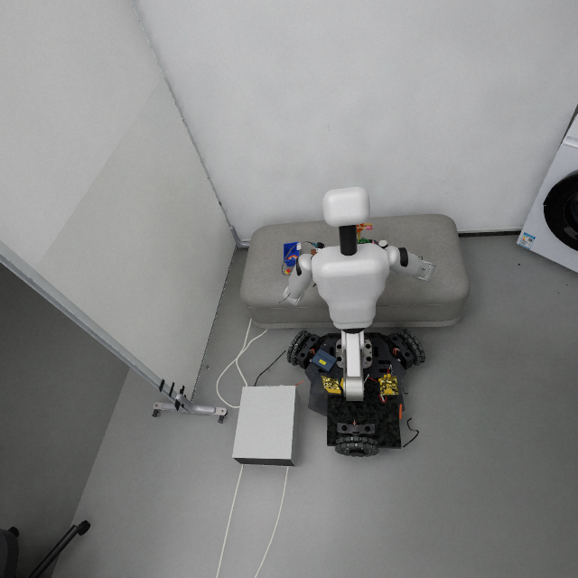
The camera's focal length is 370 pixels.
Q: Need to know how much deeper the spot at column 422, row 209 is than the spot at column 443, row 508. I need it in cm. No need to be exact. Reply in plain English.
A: By about 68 centimetres.
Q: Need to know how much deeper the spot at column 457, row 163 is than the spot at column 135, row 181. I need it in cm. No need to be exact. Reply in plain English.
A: By about 47 centimetres.
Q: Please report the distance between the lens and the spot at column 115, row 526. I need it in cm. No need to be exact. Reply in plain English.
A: Close to 174 centimetres.
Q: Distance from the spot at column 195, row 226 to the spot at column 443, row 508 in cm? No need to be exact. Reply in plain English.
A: Close to 176 centimetres.
